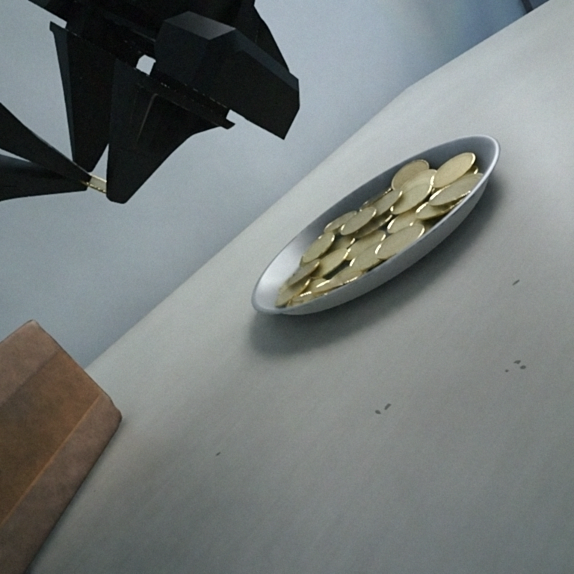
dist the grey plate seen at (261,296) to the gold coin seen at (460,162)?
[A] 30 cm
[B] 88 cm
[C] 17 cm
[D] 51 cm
[C] 17 cm
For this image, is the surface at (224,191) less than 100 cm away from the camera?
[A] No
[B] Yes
[B] Yes
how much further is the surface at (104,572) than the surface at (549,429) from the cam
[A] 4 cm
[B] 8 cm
[B] 8 cm
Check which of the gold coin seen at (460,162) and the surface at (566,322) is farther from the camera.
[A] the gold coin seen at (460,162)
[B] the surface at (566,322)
[A] the gold coin seen at (460,162)
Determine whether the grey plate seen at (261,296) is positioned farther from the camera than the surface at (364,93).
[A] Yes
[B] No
[B] No
